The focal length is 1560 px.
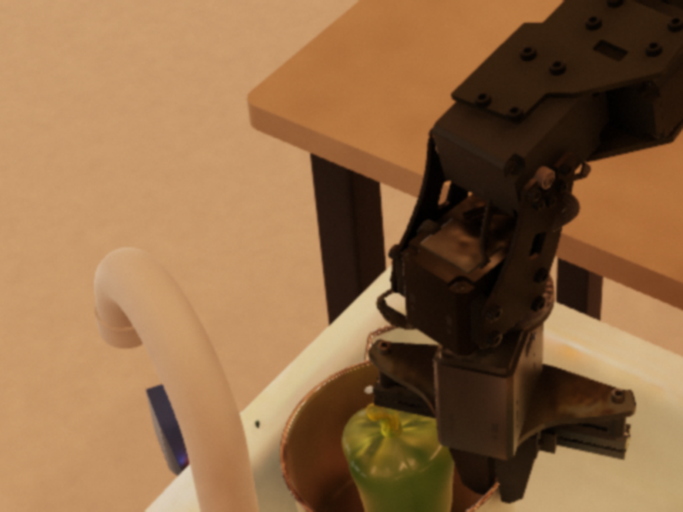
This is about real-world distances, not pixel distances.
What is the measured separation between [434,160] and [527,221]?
0.041m

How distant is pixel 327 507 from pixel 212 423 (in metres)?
0.224

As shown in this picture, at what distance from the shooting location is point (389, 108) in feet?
3.318

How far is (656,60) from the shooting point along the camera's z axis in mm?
493

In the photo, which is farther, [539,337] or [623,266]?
[623,266]

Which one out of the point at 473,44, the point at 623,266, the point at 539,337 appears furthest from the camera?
the point at 473,44

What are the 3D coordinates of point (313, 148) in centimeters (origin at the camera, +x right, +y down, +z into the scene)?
(-1.8, -7.0, 101.2)

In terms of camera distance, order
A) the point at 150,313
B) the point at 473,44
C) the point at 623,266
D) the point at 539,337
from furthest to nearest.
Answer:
1. the point at 473,44
2. the point at 623,266
3. the point at 539,337
4. the point at 150,313

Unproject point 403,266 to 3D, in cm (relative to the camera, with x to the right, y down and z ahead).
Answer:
(2.1, 0.4, 52.1)

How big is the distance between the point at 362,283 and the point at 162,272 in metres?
0.654

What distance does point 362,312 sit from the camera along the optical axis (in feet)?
2.394

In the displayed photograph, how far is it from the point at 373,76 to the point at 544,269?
0.535 metres

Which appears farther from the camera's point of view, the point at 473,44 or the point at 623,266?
the point at 473,44

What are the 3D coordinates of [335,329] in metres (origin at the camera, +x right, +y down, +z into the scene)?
(-0.003, 0.034, 0.723)

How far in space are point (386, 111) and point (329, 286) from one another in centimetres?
20.0

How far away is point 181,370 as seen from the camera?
1.564ft

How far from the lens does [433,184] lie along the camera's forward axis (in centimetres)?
52.5

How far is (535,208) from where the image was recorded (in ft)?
1.626

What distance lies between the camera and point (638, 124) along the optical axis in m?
0.508

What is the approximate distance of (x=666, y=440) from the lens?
0.689 metres

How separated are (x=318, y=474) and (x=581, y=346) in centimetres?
13.2

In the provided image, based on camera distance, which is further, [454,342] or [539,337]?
[539,337]

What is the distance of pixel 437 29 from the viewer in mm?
1072
